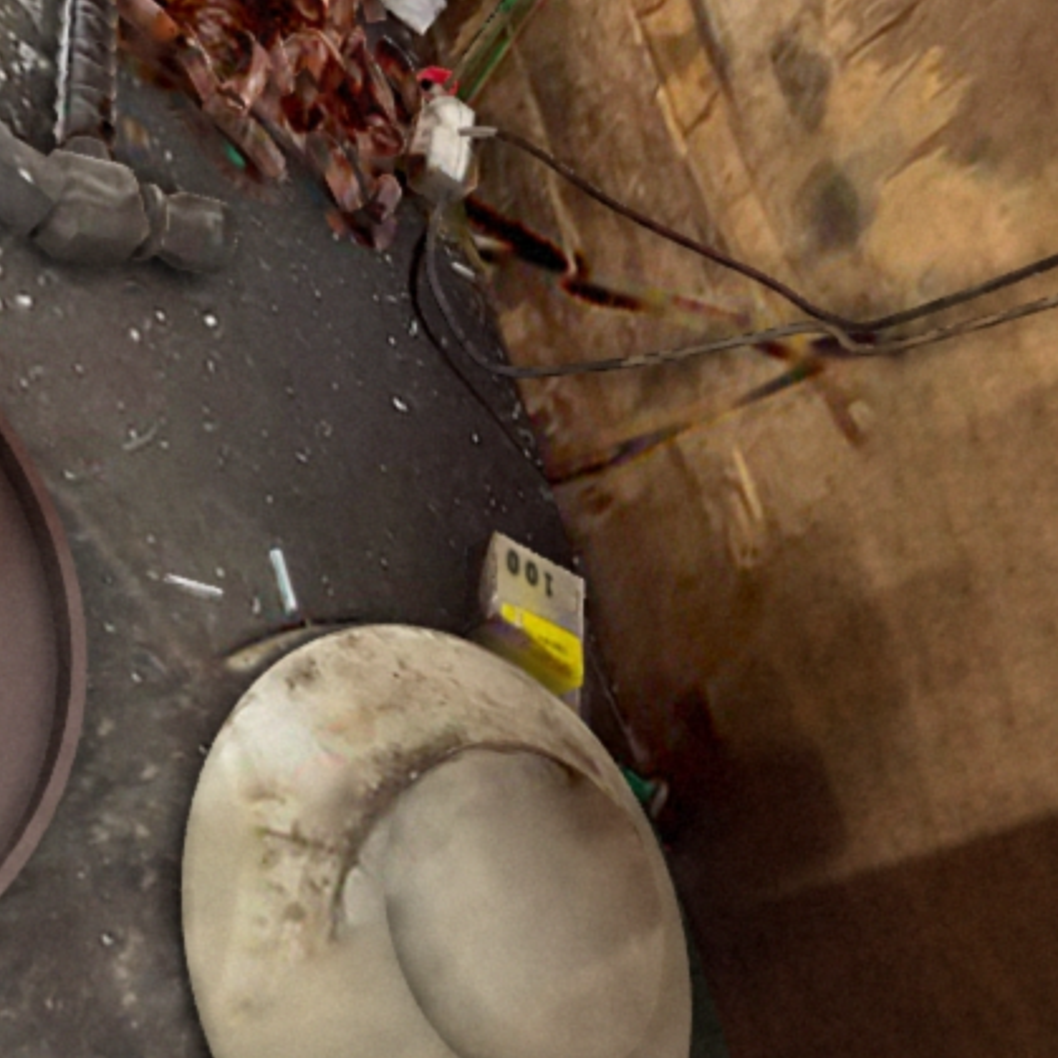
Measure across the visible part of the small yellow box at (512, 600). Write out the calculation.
Actual size ≈ 4.9 cm
Opposite edges: (466, 570), (582, 646)
Apparent size = √((582 - 466)² + (646 - 570)²) = 139 px
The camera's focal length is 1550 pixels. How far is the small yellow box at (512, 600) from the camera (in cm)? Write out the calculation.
Distance = focal length × actual size / apparent size = 1550 × 4.9 / 139 = 54.6 cm
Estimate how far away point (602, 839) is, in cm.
47.3
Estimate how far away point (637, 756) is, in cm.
57.3
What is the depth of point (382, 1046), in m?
0.417
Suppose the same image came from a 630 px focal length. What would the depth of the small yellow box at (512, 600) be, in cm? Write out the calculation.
Distance = focal length × actual size / apparent size = 630 × 4.9 / 139 = 22.2 cm
